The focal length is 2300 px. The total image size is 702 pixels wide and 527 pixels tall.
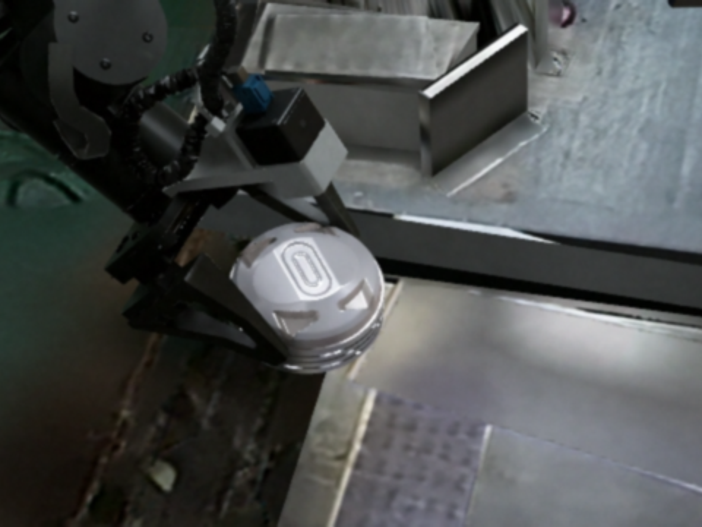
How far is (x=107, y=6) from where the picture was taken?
109.0 cm

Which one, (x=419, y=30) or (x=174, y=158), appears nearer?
(x=174, y=158)

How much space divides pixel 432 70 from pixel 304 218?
0.507 feet

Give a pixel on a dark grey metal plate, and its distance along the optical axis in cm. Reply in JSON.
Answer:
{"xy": [486, 79], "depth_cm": 135.2}

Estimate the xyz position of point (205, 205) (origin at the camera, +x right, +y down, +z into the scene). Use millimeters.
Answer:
(-75, -30, 1180)

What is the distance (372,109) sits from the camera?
4.478ft

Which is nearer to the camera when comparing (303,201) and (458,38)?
(303,201)

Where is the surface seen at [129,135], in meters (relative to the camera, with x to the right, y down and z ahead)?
(-0.110, -0.064, 1.144)

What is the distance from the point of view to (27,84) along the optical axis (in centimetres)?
112.7

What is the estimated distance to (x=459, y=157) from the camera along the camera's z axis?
4.513 feet

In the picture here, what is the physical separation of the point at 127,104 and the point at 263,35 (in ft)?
0.860

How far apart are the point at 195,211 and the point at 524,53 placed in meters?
0.272

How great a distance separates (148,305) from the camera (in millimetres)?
1167

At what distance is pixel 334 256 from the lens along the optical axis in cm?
120.5

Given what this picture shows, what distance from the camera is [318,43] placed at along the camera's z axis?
1.370 metres

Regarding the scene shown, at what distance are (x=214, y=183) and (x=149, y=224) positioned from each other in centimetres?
4.1

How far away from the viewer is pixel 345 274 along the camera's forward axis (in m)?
1.199

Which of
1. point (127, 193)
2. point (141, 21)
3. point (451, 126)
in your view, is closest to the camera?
point (141, 21)
